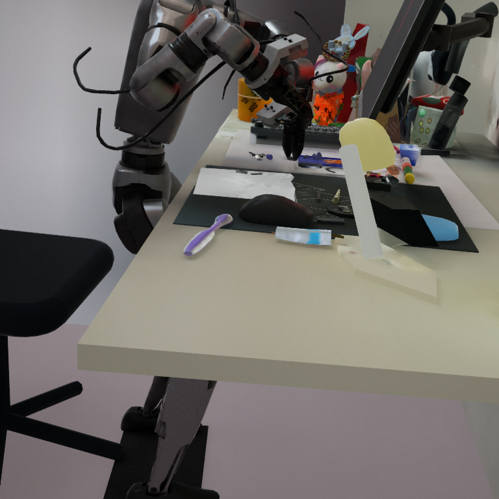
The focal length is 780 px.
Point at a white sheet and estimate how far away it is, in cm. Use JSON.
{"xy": [208, 183], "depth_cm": 146.2}
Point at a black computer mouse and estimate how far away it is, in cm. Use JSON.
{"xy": [262, 206], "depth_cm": 125.4}
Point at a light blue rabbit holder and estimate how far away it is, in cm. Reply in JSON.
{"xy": [344, 37], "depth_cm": 203.3}
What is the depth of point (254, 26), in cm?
170.1
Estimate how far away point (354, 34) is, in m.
2.14
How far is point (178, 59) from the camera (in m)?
1.26
